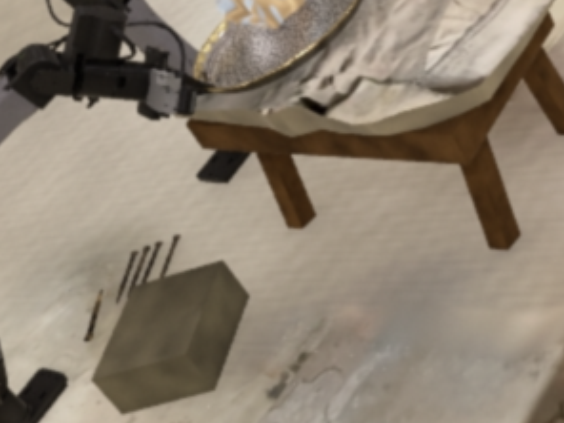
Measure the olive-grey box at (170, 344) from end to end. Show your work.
Physical size ≈ 23.0 cm
Edges: (141, 409), (206, 265)
Size in pixels = sqrt((206 - 141)^2 + (409 - 265)^2) = 158 px
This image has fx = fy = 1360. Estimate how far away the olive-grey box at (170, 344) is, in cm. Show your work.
Depth = focal length * physical size / size in pixels = 1360 * 23.0 / 158 = 198.0 cm
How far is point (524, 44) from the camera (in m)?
1.872
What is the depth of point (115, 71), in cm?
192.5
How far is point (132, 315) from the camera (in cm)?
206.4
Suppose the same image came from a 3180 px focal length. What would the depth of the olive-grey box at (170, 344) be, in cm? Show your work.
Depth = focal length * physical size / size in pixels = 3180 * 23.0 / 158 = 462.9 cm
